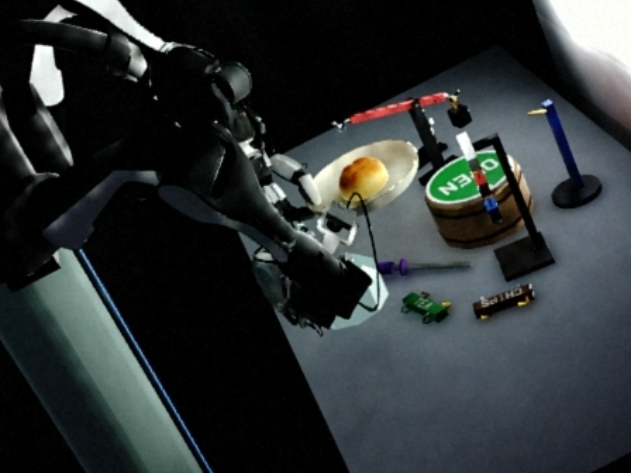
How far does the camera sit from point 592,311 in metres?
1.911

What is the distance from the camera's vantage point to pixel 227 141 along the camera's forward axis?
5.312 ft

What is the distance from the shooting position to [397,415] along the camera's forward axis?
6.210ft

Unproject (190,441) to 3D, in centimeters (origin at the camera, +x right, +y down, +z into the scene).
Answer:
(-19.2, 31.5, 219.1)

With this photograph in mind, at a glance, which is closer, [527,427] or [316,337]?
[527,427]

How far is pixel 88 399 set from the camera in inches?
80.05

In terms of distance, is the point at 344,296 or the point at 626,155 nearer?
the point at 344,296

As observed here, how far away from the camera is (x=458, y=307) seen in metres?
2.046

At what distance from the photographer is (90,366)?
2020mm

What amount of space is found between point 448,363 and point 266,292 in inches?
10.45

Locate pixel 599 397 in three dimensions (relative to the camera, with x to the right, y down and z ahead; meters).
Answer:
(0.347, 0.197, 1.760)

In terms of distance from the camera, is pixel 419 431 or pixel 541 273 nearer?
pixel 419 431

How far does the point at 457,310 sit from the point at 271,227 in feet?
1.502

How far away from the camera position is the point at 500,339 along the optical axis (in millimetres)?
1941

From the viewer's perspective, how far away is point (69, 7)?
229.7cm

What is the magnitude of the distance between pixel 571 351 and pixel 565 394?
86 millimetres

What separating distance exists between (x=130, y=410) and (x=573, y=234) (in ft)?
2.274
